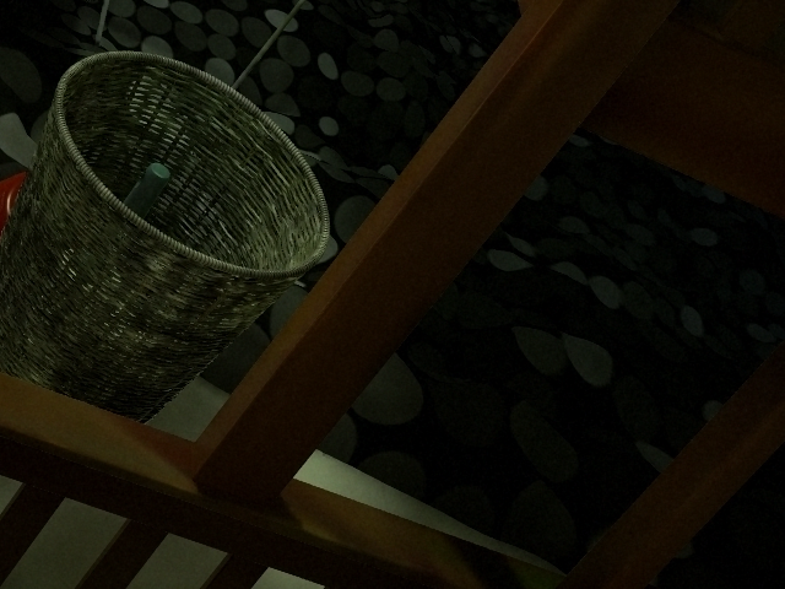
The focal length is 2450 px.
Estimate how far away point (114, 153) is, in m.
2.306
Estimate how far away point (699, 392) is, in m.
2.863
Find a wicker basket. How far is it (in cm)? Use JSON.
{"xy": [45, 241], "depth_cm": 214.0}
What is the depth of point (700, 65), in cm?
181.6
